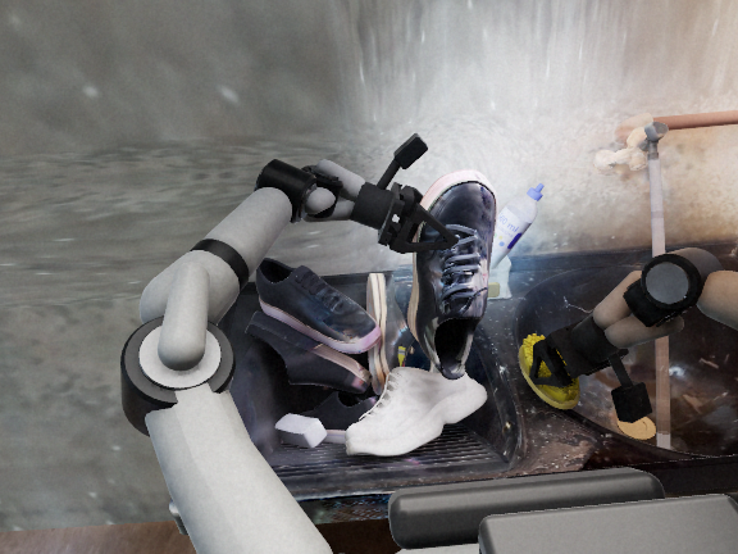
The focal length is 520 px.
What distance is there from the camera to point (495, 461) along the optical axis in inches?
29.31

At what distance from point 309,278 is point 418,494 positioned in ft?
2.065

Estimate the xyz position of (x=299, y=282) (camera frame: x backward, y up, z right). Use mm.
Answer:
(-942, -10, -127)

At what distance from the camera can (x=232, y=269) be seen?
1.627ft

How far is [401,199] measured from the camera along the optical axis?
0.705m

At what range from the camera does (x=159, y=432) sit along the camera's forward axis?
38.1 centimetres

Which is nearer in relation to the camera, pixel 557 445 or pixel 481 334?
pixel 557 445

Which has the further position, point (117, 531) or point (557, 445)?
point (117, 531)

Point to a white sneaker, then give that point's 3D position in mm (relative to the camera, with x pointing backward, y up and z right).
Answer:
(418,414), at (-815, -213, 75)

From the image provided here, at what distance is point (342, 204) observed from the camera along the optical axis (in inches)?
27.61

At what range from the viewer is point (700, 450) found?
95.0cm

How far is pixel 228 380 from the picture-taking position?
41.3cm

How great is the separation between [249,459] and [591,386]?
0.904 metres

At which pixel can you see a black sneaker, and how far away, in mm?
[456,285], 702 mm

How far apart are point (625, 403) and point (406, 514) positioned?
444 mm

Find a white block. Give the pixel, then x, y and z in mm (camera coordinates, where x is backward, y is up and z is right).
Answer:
[315,431], at (-909, -268, -94)

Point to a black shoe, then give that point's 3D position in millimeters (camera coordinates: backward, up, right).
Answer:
[344,369], at (-935, -166, -46)

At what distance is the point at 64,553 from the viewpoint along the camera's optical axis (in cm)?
149.5

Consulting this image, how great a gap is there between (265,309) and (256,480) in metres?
0.677

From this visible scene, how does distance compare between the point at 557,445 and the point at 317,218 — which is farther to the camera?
the point at 557,445

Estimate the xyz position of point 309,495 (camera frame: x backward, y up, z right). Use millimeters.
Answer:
(-675, -282, -78)
